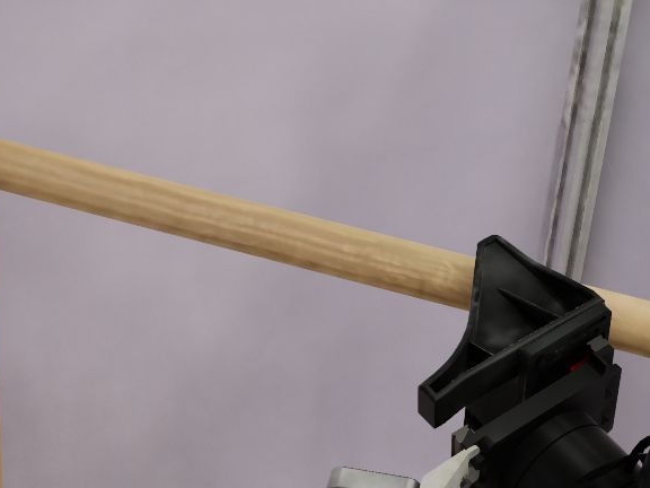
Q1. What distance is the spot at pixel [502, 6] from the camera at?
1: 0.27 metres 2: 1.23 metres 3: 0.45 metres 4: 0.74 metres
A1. 2

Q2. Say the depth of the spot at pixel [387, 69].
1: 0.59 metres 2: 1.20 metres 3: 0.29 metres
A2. 2

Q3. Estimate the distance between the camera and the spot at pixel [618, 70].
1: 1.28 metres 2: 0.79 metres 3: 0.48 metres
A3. 1

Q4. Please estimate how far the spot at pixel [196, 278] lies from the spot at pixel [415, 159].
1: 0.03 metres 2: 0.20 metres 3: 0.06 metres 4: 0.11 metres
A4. 2

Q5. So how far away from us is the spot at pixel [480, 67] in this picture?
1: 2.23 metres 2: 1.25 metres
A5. 2

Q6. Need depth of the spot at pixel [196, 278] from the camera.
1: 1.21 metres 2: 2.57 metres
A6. 1

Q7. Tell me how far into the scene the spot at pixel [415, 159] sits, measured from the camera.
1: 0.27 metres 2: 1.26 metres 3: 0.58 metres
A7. 2

